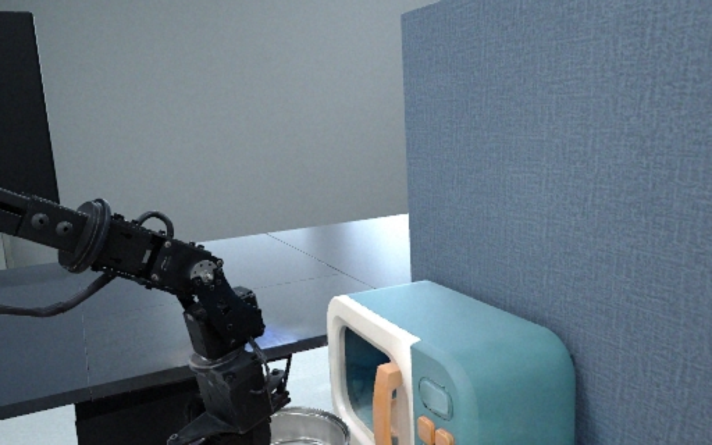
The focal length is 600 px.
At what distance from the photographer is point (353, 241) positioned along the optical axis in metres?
1.315

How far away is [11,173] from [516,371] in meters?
0.984

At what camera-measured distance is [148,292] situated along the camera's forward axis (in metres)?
0.998

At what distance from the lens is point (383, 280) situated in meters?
0.995

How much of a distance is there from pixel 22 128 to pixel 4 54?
127 millimetres

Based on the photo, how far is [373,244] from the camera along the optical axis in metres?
1.276

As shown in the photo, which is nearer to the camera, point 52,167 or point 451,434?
point 451,434

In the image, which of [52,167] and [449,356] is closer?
[449,356]

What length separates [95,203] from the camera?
0.357 metres

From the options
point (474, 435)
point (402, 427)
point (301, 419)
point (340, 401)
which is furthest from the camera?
point (340, 401)

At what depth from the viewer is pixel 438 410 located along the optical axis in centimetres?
42.0

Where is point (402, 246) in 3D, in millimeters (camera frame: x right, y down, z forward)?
(96, 50, 1234)

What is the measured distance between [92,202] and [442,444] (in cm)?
28.1

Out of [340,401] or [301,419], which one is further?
[340,401]

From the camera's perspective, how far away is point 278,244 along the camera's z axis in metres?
1.330

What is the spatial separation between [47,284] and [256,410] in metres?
0.832

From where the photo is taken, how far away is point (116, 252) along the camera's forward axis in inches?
14.26

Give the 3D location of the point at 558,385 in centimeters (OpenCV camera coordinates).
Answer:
(14.7, 11.8, 43.5)

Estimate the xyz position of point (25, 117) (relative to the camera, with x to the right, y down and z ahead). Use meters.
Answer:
(-0.583, -0.185, 1.060)

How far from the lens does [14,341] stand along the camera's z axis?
80.0 cm

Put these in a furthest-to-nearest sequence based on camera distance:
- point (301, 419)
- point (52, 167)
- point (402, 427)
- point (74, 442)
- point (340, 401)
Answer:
point (74, 442), point (52, 167), point (340, 401), point (301, 419), point (402, 427)

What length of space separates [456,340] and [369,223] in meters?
1.078

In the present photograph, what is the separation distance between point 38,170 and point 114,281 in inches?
9.54
